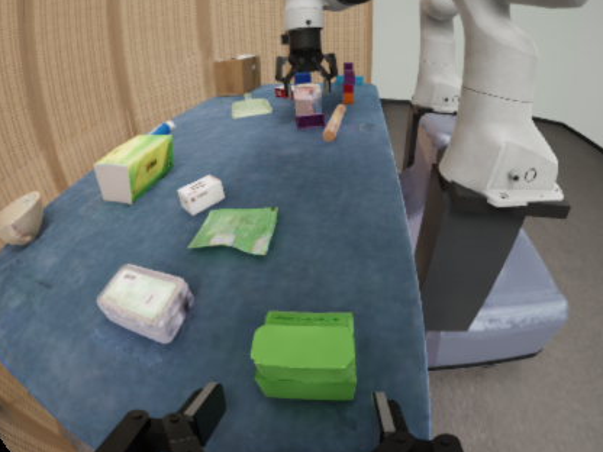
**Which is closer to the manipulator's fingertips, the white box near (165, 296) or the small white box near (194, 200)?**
The white box sits closer.

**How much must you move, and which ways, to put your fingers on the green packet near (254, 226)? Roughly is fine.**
Go 8 centimetres left, 10 centimetres up and 19 centimetres forward.

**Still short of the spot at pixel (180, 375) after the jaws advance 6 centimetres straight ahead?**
no

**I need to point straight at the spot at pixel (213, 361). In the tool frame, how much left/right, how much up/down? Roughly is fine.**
The sideways and vertical offset from the gripper's axis to the spot at pixel (213, 361) is 8 centimetres left and 1 centimetre down.

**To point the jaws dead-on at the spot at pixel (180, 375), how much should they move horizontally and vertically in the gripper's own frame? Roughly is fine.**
To center the spot at pixel (180, 375) on the tool axis, the gripper moves 10 centimetres left and 2 centimetres down.

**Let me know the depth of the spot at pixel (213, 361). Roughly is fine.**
Roughly 19 centimetres.

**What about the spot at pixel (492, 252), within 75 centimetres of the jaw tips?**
yes

